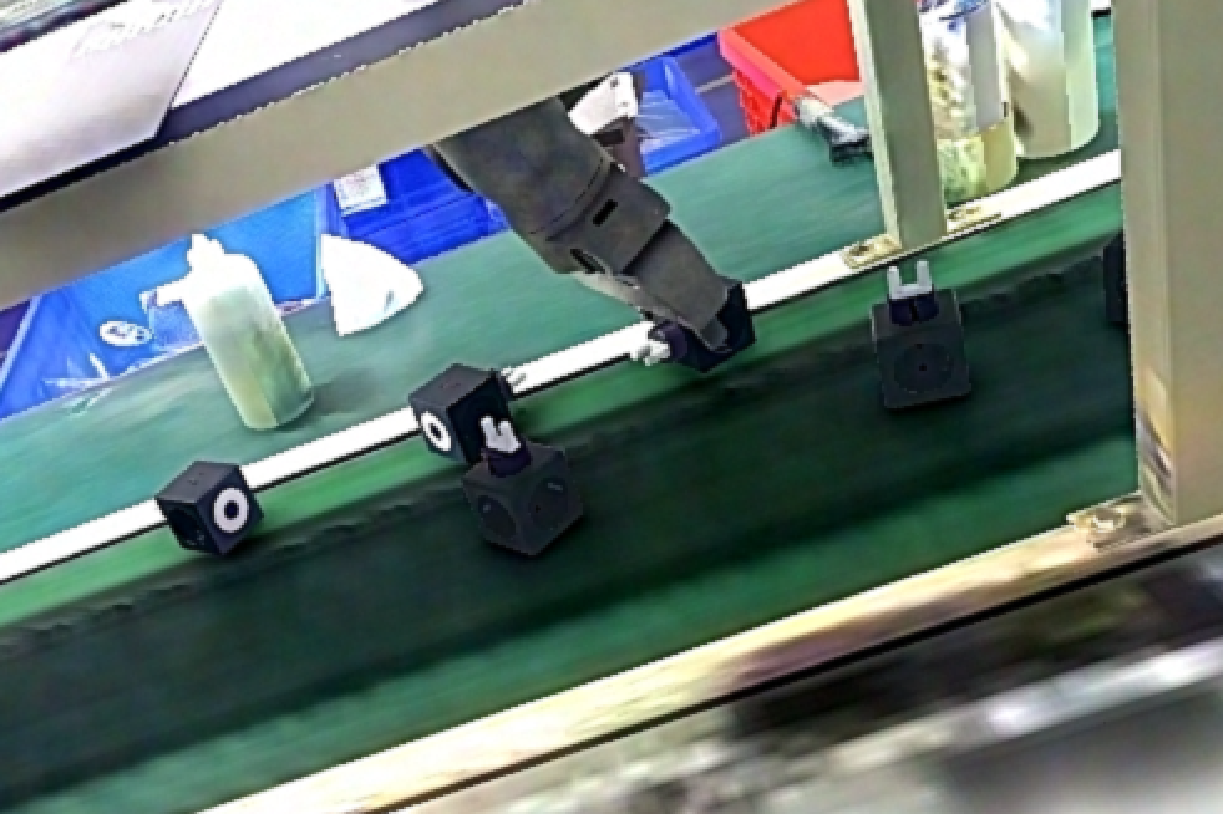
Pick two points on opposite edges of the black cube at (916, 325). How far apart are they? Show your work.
Physical size: about 8.2 cm
Endpoints: (908, 283), (930, 400)
Size in the image = sqrt((930 - 908)^2 + (400 - 283)^2) = 119 px
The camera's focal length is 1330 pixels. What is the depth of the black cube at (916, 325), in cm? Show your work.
Distance = focal length * physical size / size in the image = 1330 * 8.2 / 119 = 91.6 cm
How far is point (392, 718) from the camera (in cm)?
86.6
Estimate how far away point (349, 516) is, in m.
1.09
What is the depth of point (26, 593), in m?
1.19
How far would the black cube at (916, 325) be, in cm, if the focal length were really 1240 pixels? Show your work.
Distance = focal length * physical size / size in the image = 1240 * 8.2 / 119 = 85.4 cm
